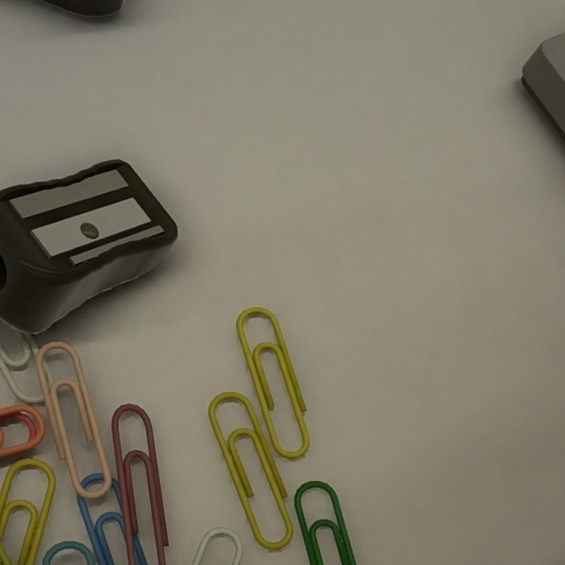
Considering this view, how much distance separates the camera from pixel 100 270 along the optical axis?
0.561 feet

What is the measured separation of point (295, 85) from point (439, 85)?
0.03 metres

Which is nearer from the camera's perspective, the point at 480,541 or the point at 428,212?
the point at 480,541

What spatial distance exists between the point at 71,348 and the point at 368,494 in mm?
58

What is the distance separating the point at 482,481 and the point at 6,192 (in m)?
0.10

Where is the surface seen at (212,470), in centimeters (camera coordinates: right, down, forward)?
(-1.2, 3.3, 17.7)

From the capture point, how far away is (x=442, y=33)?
23.4 cm

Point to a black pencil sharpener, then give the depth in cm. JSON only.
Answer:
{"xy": [57, 241], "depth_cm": 16.7}

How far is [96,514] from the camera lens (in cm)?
16.8

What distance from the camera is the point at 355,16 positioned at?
229 mm

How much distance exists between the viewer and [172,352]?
0.18m

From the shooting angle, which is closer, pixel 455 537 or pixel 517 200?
pixel 455 537

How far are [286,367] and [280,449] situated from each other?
0.051ft

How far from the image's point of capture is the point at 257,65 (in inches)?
8.51

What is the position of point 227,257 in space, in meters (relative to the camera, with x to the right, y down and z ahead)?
(-0.010, -0.005, 0.195)

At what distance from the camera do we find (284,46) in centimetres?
22.0

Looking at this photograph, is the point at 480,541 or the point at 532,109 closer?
the point at 480,541

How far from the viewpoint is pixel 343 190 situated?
20.9 centimetres
